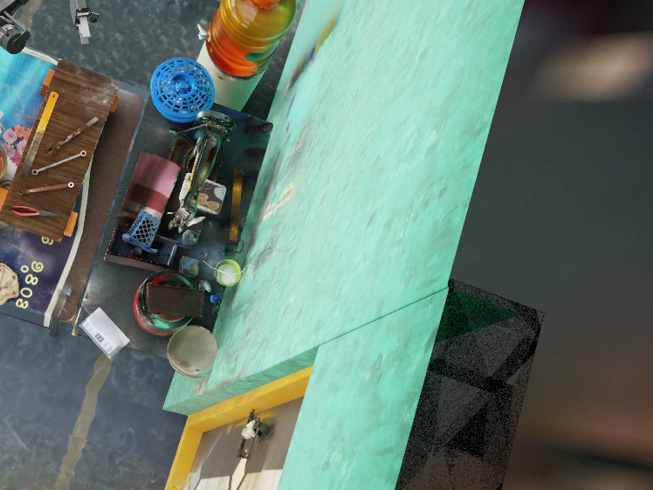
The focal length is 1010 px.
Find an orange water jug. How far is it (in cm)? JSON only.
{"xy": [236, 44], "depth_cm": 367.9}
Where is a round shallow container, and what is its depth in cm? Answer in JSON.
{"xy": [200, 354], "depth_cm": 341.1}
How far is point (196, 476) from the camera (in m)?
3.840
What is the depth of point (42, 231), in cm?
325.0
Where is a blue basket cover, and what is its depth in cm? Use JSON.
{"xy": [189, 75], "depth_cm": 342.9}
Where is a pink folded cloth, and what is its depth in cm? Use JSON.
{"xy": [146, 188], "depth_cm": 343.6}
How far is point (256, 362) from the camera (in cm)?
276.3
